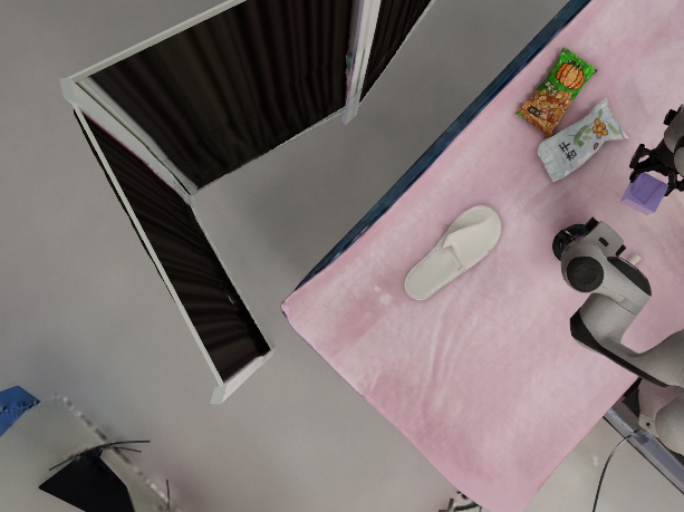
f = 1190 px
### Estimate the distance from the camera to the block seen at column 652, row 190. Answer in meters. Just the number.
2.6

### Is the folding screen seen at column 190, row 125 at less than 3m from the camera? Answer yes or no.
yes

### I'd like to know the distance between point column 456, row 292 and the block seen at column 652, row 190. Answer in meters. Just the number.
0.5

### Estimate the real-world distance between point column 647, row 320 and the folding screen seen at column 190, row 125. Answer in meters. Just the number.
1.1

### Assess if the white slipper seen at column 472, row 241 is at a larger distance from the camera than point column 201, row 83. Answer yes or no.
yes

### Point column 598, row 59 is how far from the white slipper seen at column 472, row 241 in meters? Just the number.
0.5

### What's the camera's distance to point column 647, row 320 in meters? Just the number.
2.8

